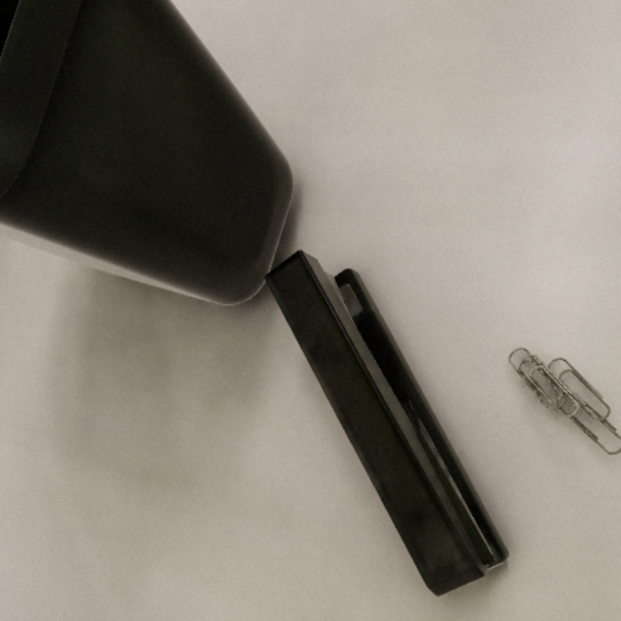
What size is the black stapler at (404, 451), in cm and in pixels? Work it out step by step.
True span: about 16.0 cm
Opposite edges: (298, 250), (474, 581)
Apparent span = sqrt((474 - 298)^2 + (581 - 250)^2) = 375 px
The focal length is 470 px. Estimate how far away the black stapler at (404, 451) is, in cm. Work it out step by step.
Depth = focal length * true span / apparent span = 470 * 16.0 / 375 = 20.1 cm
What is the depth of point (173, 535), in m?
0.297
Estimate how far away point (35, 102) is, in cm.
14.4
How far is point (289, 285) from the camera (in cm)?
22.0
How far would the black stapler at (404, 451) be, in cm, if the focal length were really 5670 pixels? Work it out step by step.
Depth = focal length * true span / apparent span = 5670 * 16.0 / 375 = 241.9 cm
